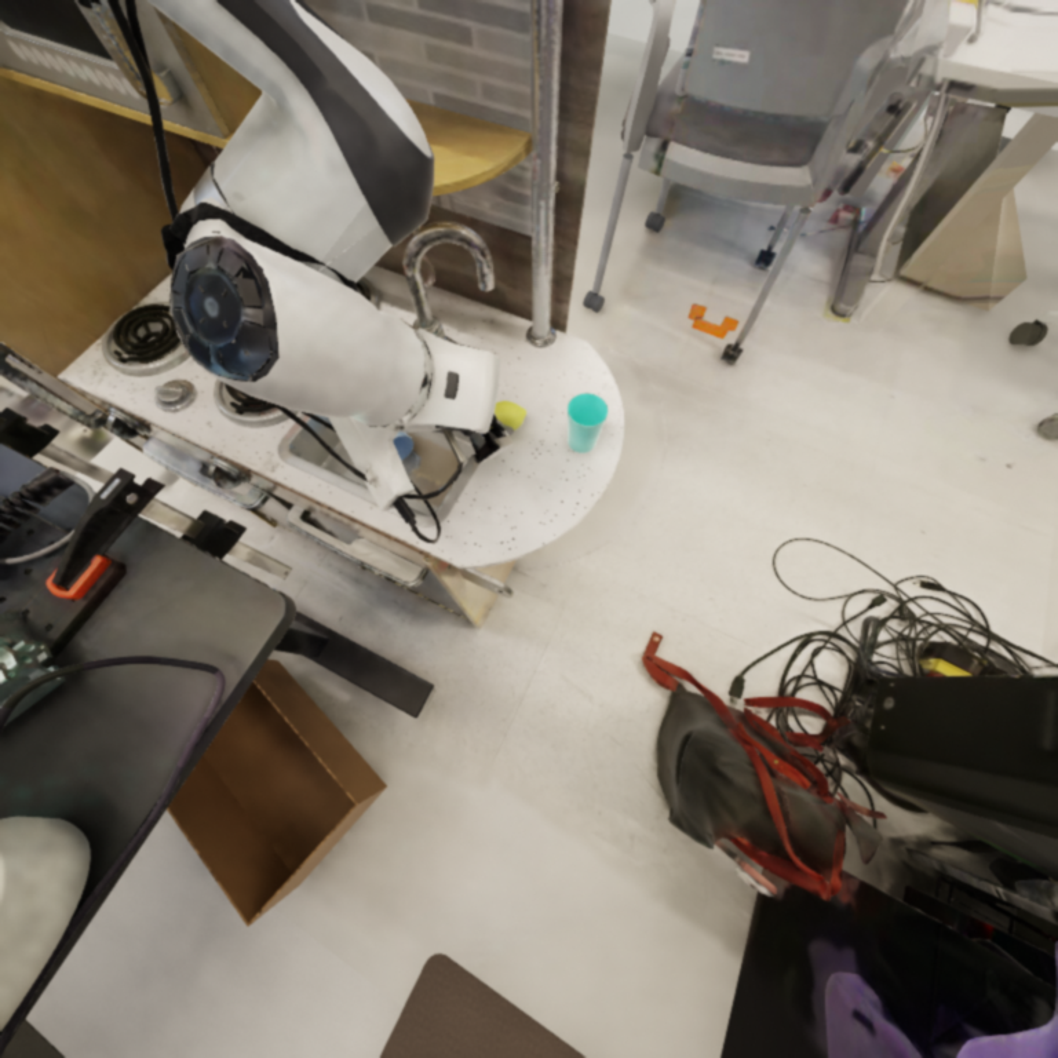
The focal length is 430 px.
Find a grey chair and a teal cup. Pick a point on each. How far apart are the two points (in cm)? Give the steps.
Grey chair: pixel (798, 97), depth ≈ 75.5 cm
Teal cup: pixel (586, 430), depth ≈ 50.9 cm
Gap in the image plane ≈ 75.7 cm
Depth gap = 75.5 - 50.9 = 24.6 cm
Total distance = √(gap in the image plane² + depth gap²) = √(75.7² + 24.6²) = 79.6 cm
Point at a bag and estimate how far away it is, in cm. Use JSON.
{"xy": [732, 783], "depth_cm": 62.7}
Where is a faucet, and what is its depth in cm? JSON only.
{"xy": [412, 251], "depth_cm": 45.4}
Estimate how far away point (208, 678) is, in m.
0.330
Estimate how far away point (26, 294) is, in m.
0.552
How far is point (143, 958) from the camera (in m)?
0.814
